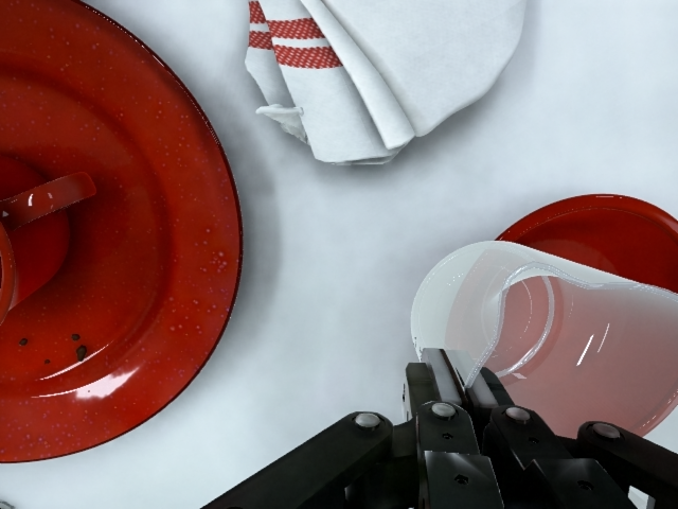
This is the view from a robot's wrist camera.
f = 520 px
lens-to-spot at (457,469) distance: 9.3 cm
lens-to-spot at (634,222) distance: 29.6 cm
farther of the spot at (319,487) and the spot at (57,329): the spot at (57,329)
the spot at (440,415) distance from lens: 11.8 cm
the spot at (532,507) vs the spot at (153,361) nearer: the spot at (532,507)
